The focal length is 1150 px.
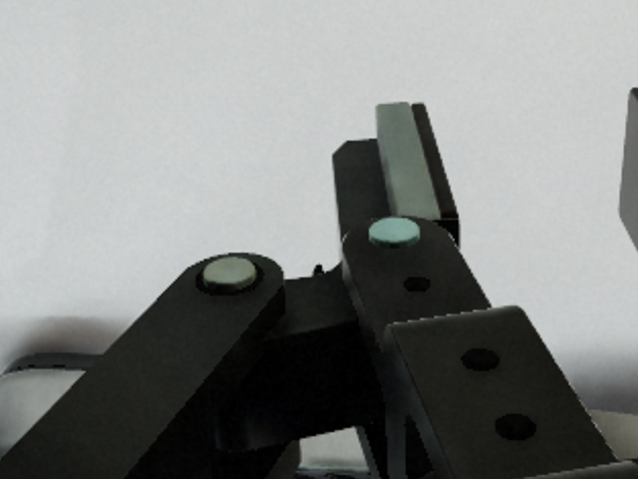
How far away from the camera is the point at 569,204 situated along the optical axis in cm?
40.3

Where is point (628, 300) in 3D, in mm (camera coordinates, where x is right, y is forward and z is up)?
(120, 454, -24)

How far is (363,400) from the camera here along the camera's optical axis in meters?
0.125

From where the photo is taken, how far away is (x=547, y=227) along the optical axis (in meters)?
0.414

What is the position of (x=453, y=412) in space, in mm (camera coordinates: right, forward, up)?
(11, 92, -14)

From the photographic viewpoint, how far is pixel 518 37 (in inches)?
13.21

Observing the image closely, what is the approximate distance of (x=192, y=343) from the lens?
113 millimetres

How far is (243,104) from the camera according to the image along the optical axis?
0.362m

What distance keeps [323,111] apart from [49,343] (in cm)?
19.6

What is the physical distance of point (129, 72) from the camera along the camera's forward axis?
0.351 meters

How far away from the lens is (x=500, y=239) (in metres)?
0.421

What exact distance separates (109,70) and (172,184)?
0.060 meters

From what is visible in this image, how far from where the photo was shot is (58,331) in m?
0.486

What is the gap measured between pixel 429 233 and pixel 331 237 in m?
0.295

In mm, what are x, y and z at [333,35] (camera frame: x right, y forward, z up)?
(4, 336, 60)

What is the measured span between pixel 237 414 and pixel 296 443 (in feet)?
0.040
